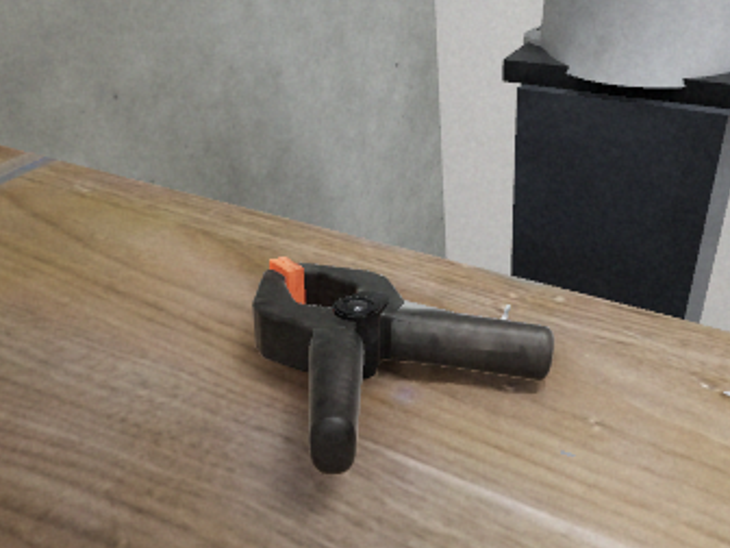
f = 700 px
Say which is nearer to the lens: the spot at pixel (407, 512) or the spot at pixel (374, 138). Answer in JSON.
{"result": "spot at pixel (407, 512)"}
From the spot at pixel (374, 138), how far is the black spring clamp seen at (309, 329)? Measure in millimetres. Answer in JSON.
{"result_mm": 929}
Please determine how far apart the spot at pixel (279, 509) and the spot at pixel (253, 355) are. Measure in millimetres. Answer in JSON.
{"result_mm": 74}
In terms of depth, which comes first from the camera: the spot at pixel (205, 540) or the spot at pixel (448, 370)? Answer in JSON.
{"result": "spot at pixel (205, 540)"}
Can you tell if the black spring clamp seen at (309, 329) is more than 600 millimeters away from the camera? Answer in JSON.
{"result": false}
